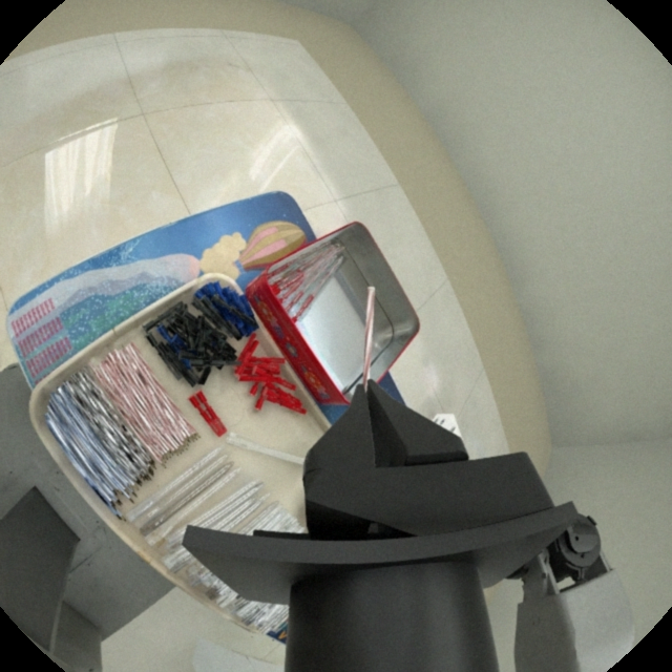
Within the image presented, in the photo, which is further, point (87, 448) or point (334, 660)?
point (87, 448)

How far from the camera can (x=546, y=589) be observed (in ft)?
0.471

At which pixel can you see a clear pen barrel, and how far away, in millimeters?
(213, 488), 266 millimeters

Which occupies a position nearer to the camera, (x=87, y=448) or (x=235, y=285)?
(x=87, y=448)

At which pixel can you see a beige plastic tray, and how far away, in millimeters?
[275, 420], 336 millimeters

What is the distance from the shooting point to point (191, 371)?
0.281 m

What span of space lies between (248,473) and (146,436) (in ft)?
0.395

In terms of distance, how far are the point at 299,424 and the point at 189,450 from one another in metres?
0.138

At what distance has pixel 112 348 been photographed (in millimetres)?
238

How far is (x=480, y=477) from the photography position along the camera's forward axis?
7.1 cm

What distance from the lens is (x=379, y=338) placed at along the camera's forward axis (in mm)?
463

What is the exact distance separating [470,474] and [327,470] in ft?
0.133

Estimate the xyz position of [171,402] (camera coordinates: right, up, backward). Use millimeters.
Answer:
(-166, -68, -265)

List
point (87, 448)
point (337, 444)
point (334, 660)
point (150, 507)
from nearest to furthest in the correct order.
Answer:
1. point (334, 660)
2. point (337, 444)
3. point (87, 448)
4. point (150, 507)

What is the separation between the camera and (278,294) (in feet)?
1.204

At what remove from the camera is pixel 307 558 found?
0.052 m

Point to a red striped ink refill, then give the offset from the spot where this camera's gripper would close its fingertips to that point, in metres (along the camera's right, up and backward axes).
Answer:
(371,314), offset (0.001, 0.039, 0.024)

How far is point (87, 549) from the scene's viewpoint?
290mm

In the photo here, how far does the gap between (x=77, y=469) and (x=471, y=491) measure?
0.323 m

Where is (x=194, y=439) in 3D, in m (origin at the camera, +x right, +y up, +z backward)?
(-0.148, -0.108, -0.274)
